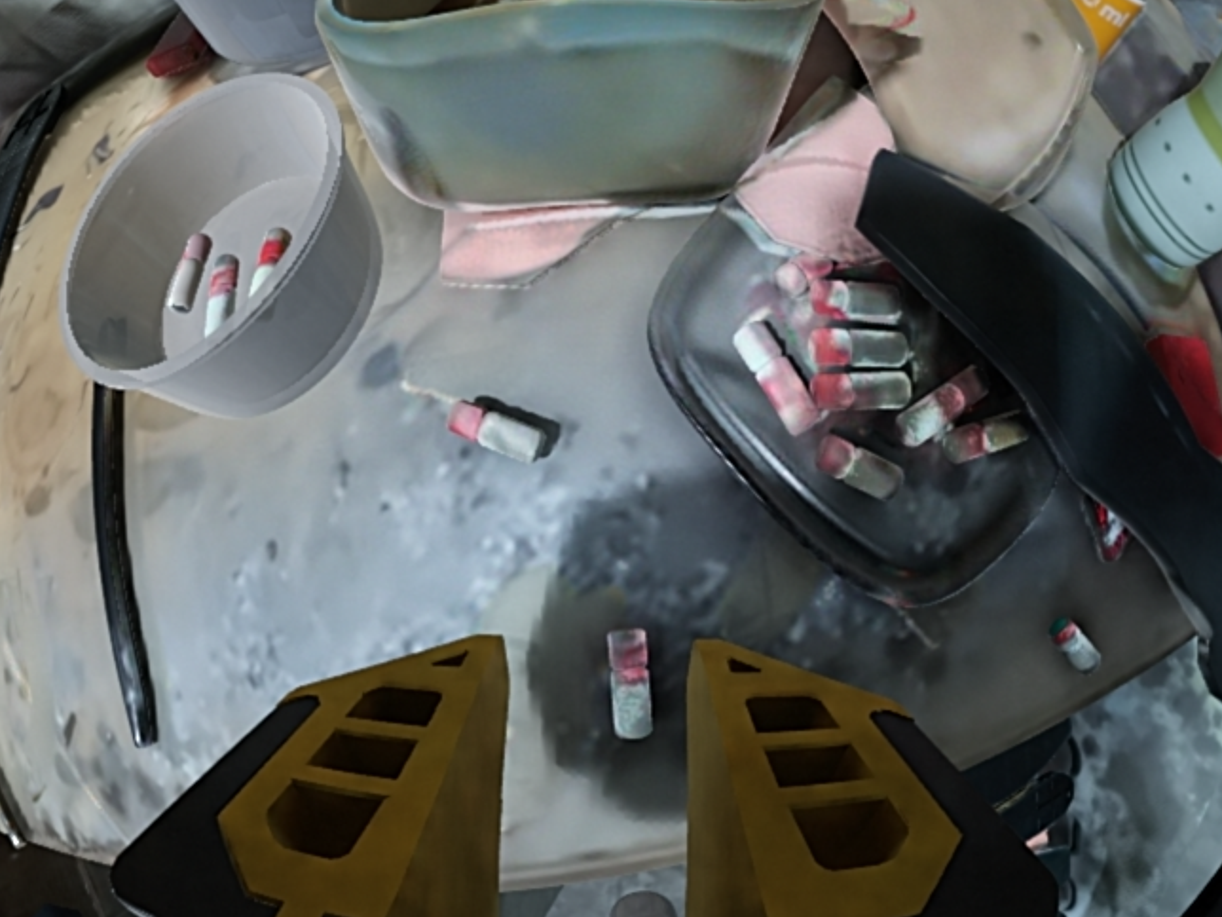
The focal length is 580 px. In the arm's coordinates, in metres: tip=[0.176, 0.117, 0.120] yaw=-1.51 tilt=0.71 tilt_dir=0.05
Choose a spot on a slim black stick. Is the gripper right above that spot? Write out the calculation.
Slim black stick: at (99, 447)
Where the gripper would land: (600, 636)
Offset right in the picture ≈ -0.159 m
Offset up in the picture ≈ 0.043 m
Picture right, in the arm's axes = (cos(yaw), sin(yaw)) = (cos(-1.51), sin(-1.51)) = (0.061, -0.998)
Picture up, in the arm's axes = (-sin(yaw), cos(yaw)) = (0.998, 0.061)
Move = offset right × picture right + offset up × picture up = -0.159 × (0.061, -0.998) + 0.043 × (0.998, 0.061) = (0.033, 0.161) m
New position = tip + move = (0.176, 0.117) + (0.033, 0.161) = (0.209, 0.278) m
Distance to move = √(0.033² + 0.161²) = 0.164 m
Lined up (within 0.02 m)? 0.164 ≥ 0.02, so no
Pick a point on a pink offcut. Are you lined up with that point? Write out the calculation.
Pink offcut: at (814, 217)
Where the gripper would land: (600, 636)
Offset right in the picture ≈ 0.049 m
Offset up in the picture ≈ 0.097 m
Picture right, in the arm's axes = (cos(yaw), sin(yaw)) = (cos(-1.51), sin(-1.51)) = (0.061, -0.998)
Picture up, in the arm's axes = (-sin(yaw), cos(yaw)) = (0.998, 0.061)
Move = offset right × picture right + offset up × picture up = 0.049 × (0.061, -0.998) + 0.097 × (0.998, 0.061) = (0.100, -0.043) m
New position = tip + move = (0.176, 0.117) + (0.100, -0.043) = (0.276, 0.074) m
Distance to move = √(0.100² + (-0.043)²) = 0.109 m
Lined up (within 0.02 m)? 0.109 ≥ 0.02, so no
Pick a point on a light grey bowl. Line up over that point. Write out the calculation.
Light grey bowl: at (224, 181)
Where the gripper would land: (600, 636)
Offset right in the picture ≈ -0.125 m
Offset up in the picture ≈ 0.129 m
Picture right, in the arm's axes = (cos(yaw), sin(yaw)) = (cos(-1.51), sin(-1.51)) = (0.061, -0.998)
Picture up, in the arm's axes = (-sin(yaw), cos(yaw)) = (0.998, 0.061)
Move = offset right × picture right + offset up × picture up = -0.125 × (0.061, -0.998) + 0.129 × (0.998, 0.061) = (0.121, 0.133) m
New position = tip + move = (0.176, 0.117) + (0.121, 0.133) = (0.297, 0.250) m
Distance to move = √(0.121² + 0.133²) = 0.180 m
Lined up before moving (within 0.02 m)? 0.180 ≥ 0.02, so no
